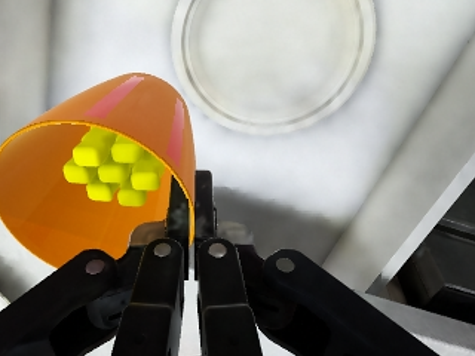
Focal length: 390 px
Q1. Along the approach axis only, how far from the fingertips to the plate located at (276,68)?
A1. approx. 231 mm

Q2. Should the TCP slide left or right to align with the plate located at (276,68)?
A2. right

